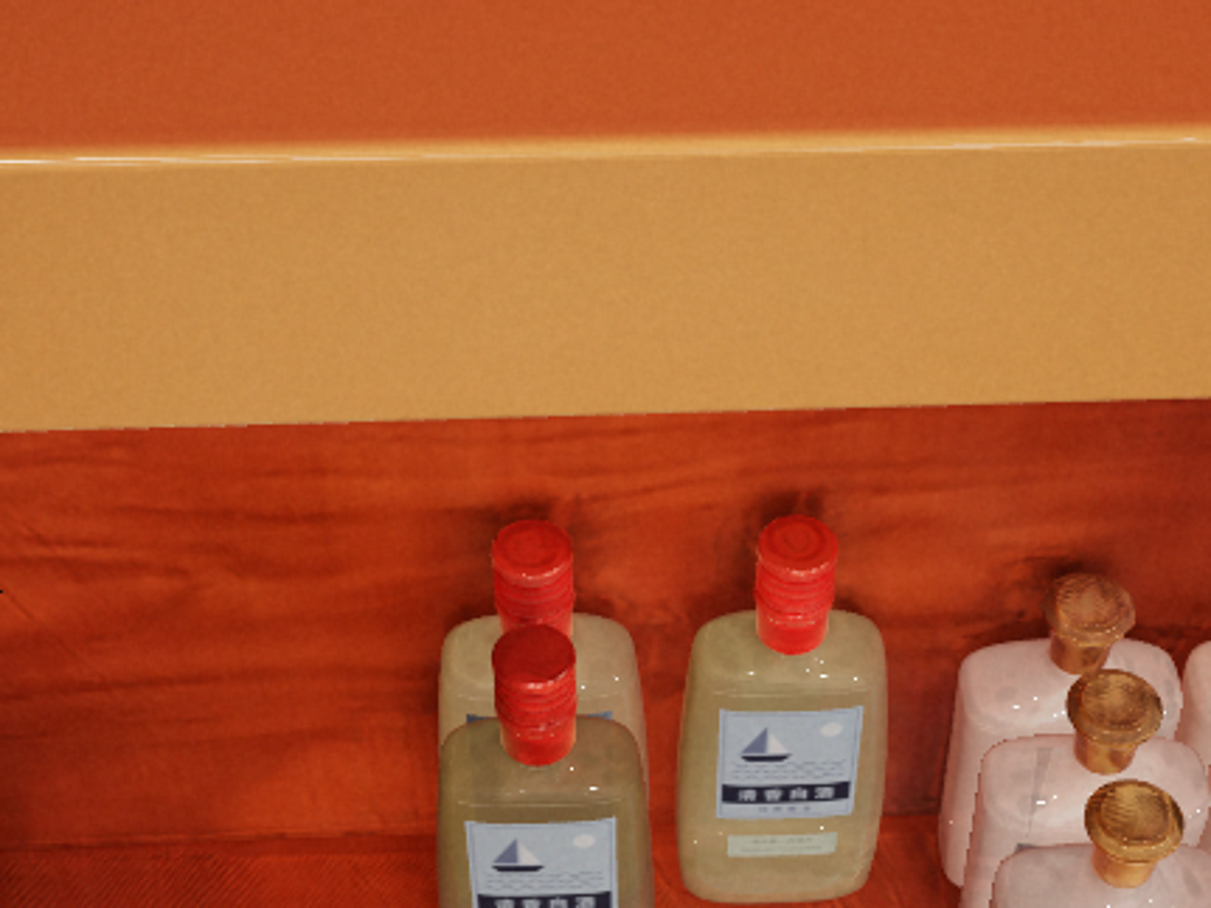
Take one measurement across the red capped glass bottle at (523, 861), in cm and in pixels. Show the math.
Actual span ~ 6.2 cm
Opposite edges: (436, 861), (651, 861)
Apparent span = 651 - 436 = 215 px
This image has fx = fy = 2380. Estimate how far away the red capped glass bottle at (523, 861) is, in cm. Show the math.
Depth = focal length * actual span / apparent span = 2380 * 6.2 / 215 = 68.6 cm
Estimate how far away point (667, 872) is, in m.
0.781
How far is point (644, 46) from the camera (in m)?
0.256
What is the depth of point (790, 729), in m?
0.697
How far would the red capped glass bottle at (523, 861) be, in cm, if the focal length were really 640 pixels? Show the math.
Depth = focal length * actual span / apparent span = 640 * 6.2 / 215 = 18.5 cm
